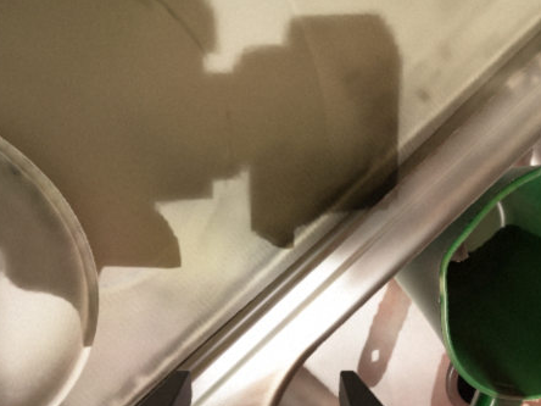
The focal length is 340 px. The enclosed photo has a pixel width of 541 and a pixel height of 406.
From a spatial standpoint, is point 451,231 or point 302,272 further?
point 451,231

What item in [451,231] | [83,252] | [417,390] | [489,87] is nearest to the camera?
[83,252]

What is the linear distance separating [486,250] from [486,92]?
21.0cm

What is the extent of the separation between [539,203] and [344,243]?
0.708 feet

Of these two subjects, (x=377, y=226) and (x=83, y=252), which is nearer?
(x=83, y=252)

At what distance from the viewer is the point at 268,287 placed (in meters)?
0.15

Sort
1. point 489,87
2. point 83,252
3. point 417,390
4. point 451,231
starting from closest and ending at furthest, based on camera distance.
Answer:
point 83,252 < point 489,87 < point 451,231 < point 417,390

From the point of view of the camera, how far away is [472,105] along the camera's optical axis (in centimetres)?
14.5

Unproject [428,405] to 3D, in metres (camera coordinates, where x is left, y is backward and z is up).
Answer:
(-0.156, -0.336, -0.199)

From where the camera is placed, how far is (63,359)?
122mm

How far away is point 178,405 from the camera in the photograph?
9.1cm

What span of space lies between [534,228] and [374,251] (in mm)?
212

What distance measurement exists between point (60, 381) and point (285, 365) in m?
0.09

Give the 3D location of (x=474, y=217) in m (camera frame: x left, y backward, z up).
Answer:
(-0.110, -0.181, -0.008)

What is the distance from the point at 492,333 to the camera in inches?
10.27

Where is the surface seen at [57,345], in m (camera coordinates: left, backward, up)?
(0.074, -0.125, -0.050)

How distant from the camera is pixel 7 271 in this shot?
0.409 ft

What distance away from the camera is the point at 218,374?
0.15 metres

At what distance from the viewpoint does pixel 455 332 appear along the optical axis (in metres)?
0.26

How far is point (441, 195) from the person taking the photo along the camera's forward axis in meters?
0.15

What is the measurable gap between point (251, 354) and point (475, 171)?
0.431 feet

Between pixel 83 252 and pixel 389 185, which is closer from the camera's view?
pixel 83 252

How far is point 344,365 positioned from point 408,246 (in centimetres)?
20.0
